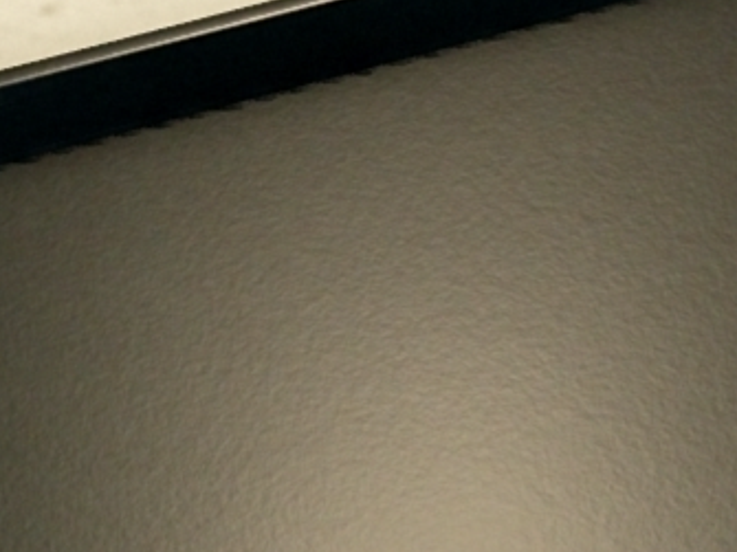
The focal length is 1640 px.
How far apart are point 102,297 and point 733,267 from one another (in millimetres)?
95

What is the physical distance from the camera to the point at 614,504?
0.228m

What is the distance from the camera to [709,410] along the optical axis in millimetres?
234

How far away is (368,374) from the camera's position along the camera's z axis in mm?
240

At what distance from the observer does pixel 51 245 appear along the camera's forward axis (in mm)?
254

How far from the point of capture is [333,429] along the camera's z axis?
236 mm

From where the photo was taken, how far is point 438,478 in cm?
23.1

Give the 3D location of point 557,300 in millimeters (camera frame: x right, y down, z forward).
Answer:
(28, 4, 244)

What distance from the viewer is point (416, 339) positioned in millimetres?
242

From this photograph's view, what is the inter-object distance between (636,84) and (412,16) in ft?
0.123

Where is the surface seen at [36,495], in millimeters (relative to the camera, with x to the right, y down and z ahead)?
(-48, 31, 234)

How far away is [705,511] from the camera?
22.6 cm

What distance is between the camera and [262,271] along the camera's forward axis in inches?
9.82

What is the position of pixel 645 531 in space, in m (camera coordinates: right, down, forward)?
(0.038, 0.035, 0.226)
